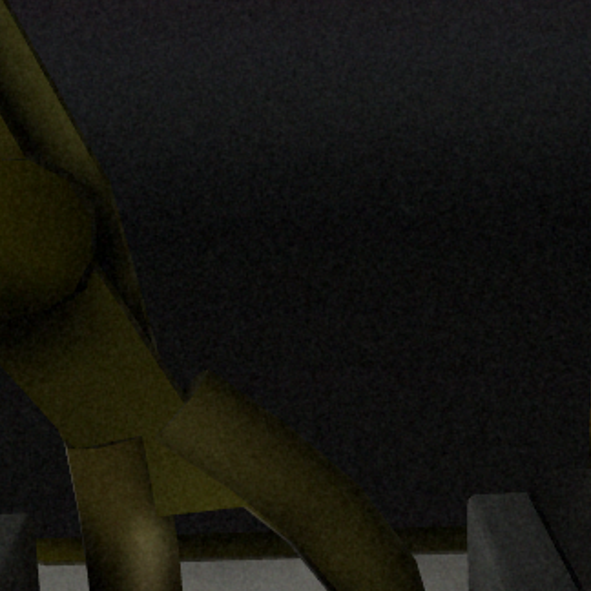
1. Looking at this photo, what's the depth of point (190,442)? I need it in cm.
8.5 centimeters
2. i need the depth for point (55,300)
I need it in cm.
8.3 centimeters
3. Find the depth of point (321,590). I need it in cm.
18.7 centimeters
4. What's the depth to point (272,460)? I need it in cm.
8.5 centimeters
